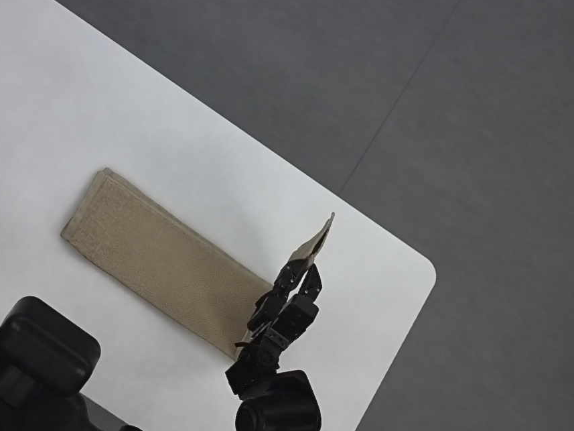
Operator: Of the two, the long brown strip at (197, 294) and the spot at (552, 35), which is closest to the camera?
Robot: the long brown strip at (197, 294)
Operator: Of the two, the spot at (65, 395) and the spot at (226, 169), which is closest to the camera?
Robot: the spot at (65, 395)
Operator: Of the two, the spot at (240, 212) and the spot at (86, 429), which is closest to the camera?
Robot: the spot at (86, 429)
